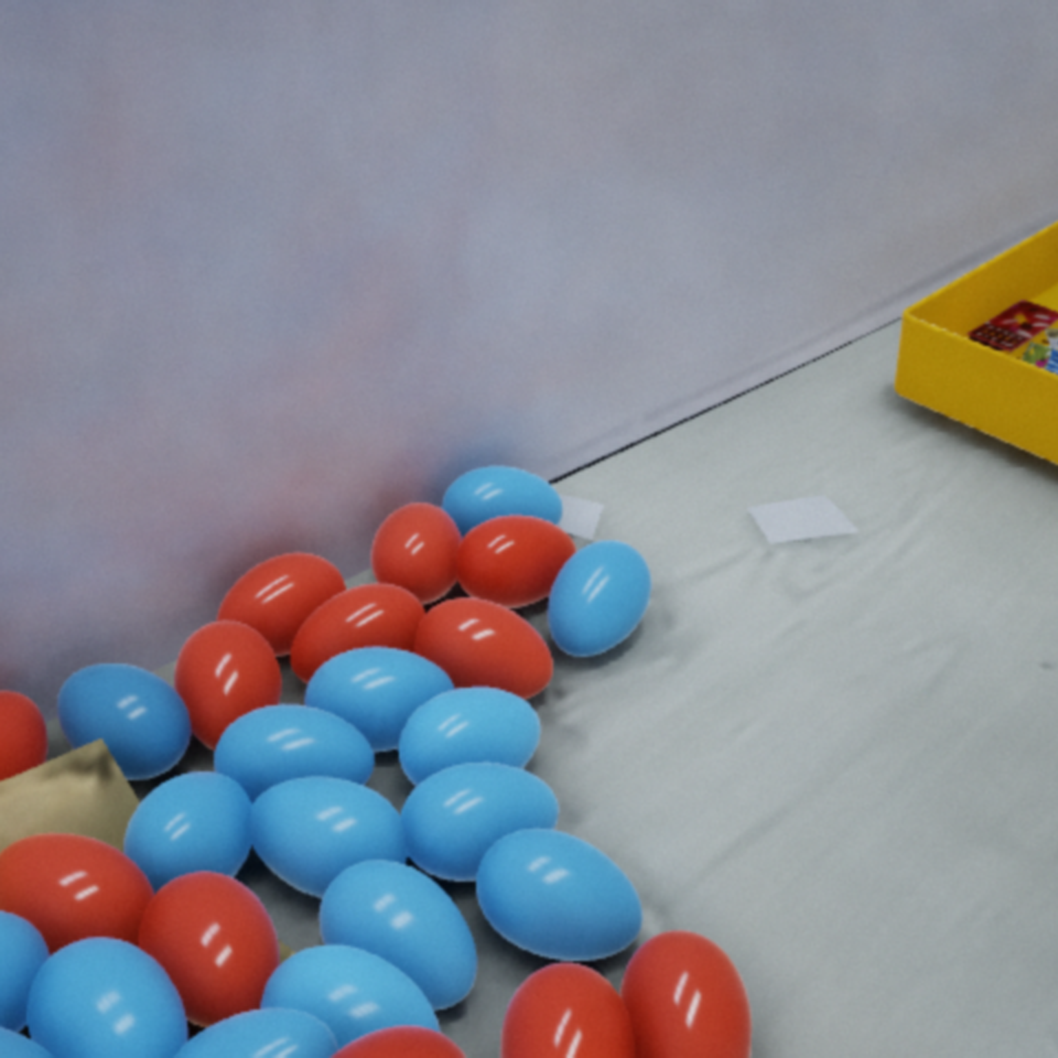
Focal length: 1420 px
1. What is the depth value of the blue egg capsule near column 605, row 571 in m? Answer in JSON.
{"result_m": 0.411}
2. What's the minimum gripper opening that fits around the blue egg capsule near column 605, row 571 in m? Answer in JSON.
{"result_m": 0.028}
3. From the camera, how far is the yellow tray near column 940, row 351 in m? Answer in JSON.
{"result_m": 0.513}
